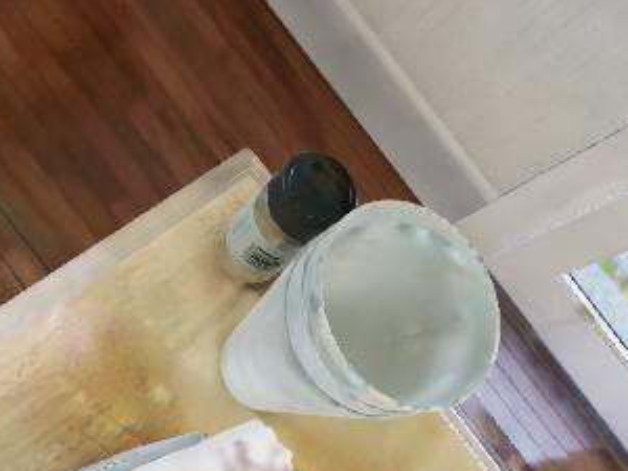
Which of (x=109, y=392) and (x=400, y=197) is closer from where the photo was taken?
(x=109, y=392)

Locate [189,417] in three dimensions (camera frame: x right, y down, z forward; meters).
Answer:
(-0.073, 0.106, 0.379)

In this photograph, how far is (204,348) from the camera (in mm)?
398

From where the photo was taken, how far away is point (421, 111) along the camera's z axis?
5.338 ft

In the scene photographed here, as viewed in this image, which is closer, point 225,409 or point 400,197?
point 225,409

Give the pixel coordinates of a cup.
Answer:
[245, 365]

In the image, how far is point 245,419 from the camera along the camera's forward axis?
395 millimetres

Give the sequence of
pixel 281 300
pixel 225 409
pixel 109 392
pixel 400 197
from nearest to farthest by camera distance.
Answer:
pixel 281 300 < pixel 109 392 < pixel 225 409 < pixel 400 197

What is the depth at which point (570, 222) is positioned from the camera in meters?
1.547

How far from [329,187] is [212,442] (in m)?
0.176

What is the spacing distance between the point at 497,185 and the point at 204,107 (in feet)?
2.300

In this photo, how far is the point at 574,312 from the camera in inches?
65.66

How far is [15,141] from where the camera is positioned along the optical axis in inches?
51.76

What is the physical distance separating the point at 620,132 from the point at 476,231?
0.441m

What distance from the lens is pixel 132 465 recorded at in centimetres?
22.9

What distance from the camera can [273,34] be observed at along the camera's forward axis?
173.0 cm

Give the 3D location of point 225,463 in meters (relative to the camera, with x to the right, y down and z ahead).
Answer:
(-0.028, 0.071, 0.203)

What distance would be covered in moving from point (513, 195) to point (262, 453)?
1.455m
